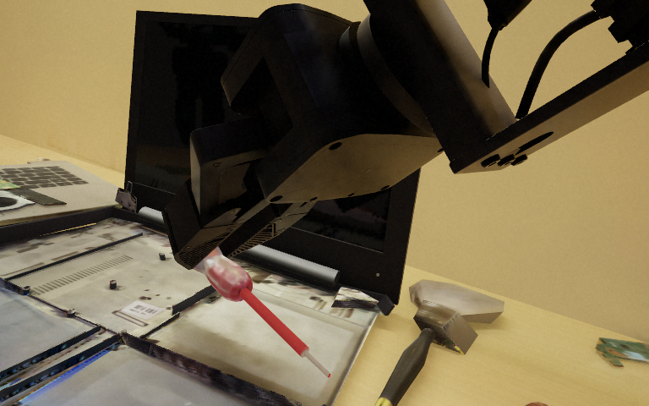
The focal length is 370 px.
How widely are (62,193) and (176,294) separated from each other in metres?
0.290

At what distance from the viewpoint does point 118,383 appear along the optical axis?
20.5 centimetres

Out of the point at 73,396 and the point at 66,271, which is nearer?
the point at 73,396

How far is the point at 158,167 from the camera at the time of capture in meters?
0.427

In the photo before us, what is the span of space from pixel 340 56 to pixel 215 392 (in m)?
0.190

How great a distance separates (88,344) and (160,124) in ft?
0.857

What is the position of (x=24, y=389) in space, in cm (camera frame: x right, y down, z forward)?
(-15.6, 9.7, 19.0)

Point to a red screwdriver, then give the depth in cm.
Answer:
(231, 284), 21.3 cm

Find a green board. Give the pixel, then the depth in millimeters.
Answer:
(629, 351), 333 millimeters

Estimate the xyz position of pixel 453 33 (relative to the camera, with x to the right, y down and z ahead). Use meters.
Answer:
(0.042, -0.055, 0.120)

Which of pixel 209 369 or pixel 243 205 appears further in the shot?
pixel 209 369

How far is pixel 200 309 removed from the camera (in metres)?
0.285

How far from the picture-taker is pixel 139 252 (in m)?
0.361

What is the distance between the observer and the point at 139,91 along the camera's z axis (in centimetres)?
42.6

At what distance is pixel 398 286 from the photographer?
12.89 inches

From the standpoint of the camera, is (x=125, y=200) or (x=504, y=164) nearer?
(x=504, y=164)

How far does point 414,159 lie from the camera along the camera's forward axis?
157 millimetres

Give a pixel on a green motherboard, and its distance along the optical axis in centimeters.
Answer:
(21, 200), 41.8 centimeters

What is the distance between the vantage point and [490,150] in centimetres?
9.4

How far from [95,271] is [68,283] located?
24mm
